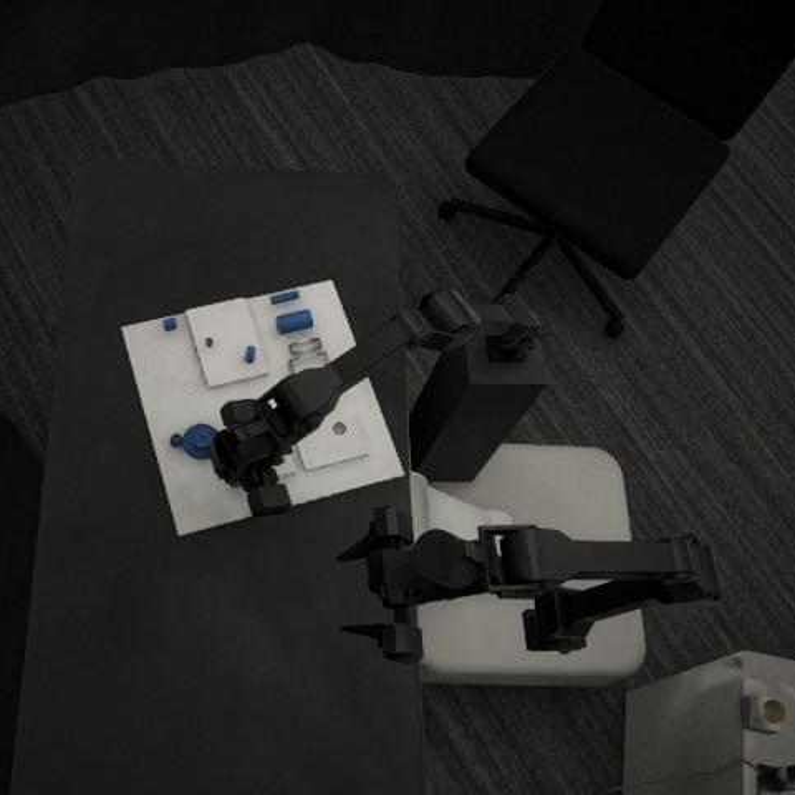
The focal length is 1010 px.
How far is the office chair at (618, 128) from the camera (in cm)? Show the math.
Actual span ≈ 47.2 cm
Edge pixels: (538, 77), (707, 185)
Span in the image = √((707 - 538)² + (185 - 77)²) = 201 px
Depth = focal length · actual span / span in the image = 1010 · 47.2 / 201 = 237.2 cm
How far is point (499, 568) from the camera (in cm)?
117.6
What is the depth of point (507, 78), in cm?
302.7
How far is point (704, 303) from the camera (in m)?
2.759
